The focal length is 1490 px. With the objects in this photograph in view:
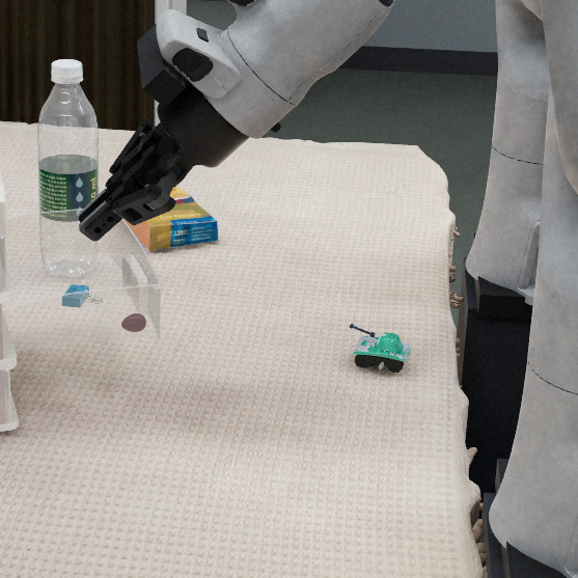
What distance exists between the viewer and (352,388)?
1379mm

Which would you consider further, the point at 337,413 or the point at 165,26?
the point at 337,413

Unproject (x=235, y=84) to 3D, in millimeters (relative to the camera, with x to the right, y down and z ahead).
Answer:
(-45, -169, 1224)

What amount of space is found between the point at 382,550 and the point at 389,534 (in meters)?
0.022

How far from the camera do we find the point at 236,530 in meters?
1.160

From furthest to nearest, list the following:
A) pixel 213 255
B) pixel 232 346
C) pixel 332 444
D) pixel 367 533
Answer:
pixel 213 255 > pixel 232 346 > pixel 332 444 > pixel 367 533

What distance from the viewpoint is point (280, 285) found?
1.587 m

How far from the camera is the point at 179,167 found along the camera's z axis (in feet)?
4.154

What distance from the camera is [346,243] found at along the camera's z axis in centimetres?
169.8

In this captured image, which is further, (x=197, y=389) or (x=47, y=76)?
(x=47, y=76)

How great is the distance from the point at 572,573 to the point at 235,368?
435mm

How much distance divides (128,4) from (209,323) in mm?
1025

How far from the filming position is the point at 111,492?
1202 mm

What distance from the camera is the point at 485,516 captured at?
1204 millimetres

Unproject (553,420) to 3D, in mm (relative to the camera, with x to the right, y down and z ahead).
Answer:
(190, 95, 1070)

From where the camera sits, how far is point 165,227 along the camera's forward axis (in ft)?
5.411

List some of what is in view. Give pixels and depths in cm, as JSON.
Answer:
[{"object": "clear water bottle", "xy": [66, 143], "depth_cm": 151.1}]

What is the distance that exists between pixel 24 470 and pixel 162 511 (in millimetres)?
129
